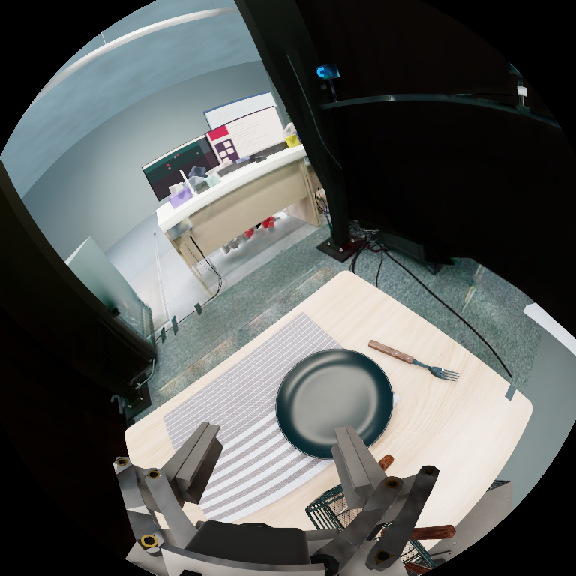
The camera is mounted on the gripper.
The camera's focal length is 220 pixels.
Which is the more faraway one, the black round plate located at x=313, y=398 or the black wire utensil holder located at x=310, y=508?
the black round plate

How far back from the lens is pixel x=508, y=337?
roughly 769 mm

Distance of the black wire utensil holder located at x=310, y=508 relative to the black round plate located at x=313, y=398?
roughly 217 mm

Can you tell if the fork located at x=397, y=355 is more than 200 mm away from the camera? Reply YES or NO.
YES

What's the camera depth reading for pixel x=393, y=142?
roughly 915 mm

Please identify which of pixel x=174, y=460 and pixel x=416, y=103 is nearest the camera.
pixel x=174, y=460

